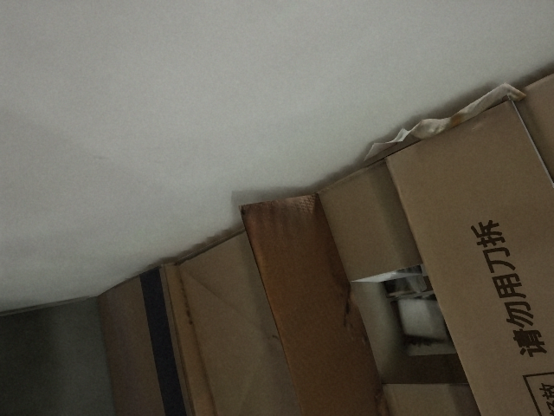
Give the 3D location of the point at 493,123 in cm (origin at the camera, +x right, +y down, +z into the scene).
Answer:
(27.7, -10.8, 41.9)

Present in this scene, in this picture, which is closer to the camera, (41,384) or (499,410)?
(499,410)

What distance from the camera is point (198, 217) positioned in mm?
695

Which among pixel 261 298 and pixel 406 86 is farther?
pixel 261 298

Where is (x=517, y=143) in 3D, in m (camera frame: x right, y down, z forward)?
(0.298, -0.080, 0.406)

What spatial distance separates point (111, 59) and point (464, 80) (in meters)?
0.400

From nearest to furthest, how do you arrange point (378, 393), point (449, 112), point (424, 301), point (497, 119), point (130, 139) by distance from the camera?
1. point (130, 139)
2. point (497, 119)
3. point (449, 112)
4. point (378, 393)
5. point (424, 301)

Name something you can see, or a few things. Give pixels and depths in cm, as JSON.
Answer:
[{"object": "big carton", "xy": [138, 306], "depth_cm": 110.4}]

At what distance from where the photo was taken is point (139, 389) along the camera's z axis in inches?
45.34

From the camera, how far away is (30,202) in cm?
41.8

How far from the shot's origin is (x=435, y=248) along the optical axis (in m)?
0.445

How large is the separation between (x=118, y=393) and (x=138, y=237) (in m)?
1.005

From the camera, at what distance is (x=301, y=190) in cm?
70.0

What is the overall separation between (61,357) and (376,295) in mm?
1337

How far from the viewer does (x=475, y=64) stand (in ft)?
1.252

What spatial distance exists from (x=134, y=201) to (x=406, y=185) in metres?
0.409

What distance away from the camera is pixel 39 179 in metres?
0.370

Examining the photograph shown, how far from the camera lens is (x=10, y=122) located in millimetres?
270
